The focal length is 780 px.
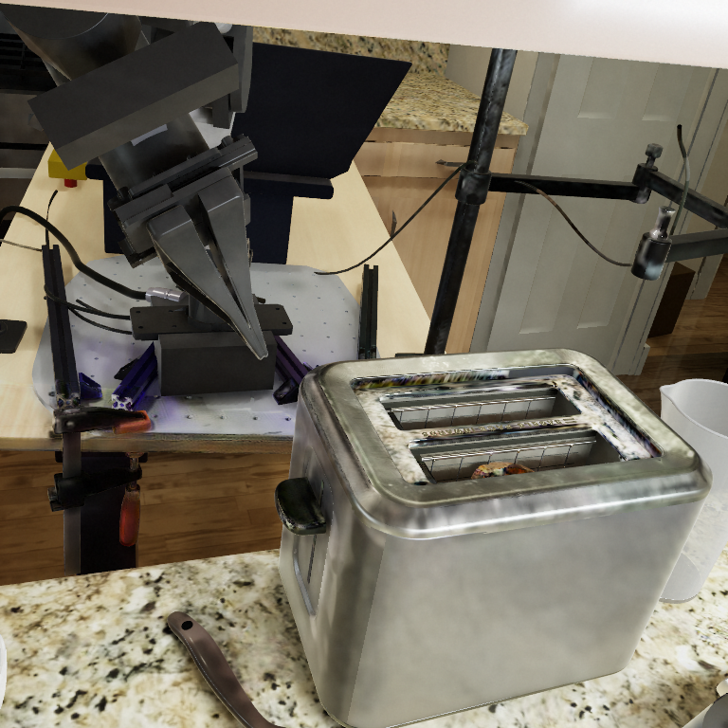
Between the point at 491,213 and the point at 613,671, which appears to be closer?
the point at 613,671

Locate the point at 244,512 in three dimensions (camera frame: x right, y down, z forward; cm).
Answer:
(-31.1, 38.5, 202.8)

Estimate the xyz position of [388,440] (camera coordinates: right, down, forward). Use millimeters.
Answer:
(16, 49, 506)

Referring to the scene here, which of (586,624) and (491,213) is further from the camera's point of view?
(491,213)

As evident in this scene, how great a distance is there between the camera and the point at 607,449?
1.833ft

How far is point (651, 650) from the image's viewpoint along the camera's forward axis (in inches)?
24.75

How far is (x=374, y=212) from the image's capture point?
1620 millimetres

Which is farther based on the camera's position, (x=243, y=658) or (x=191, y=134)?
(x=243, y=658)

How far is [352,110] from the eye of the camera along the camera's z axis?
1.230m

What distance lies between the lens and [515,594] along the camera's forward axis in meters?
0.488

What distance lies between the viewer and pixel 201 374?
0.960 metres

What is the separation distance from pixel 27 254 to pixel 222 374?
48.6 cm

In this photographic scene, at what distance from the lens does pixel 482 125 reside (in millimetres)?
932

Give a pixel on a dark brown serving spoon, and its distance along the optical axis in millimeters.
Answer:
(222, 670), 540 millimeters

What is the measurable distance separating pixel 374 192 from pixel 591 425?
1763 millimetres

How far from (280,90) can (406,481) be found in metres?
0.886

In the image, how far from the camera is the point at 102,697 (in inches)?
20.79

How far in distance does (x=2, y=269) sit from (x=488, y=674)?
980 millimetres
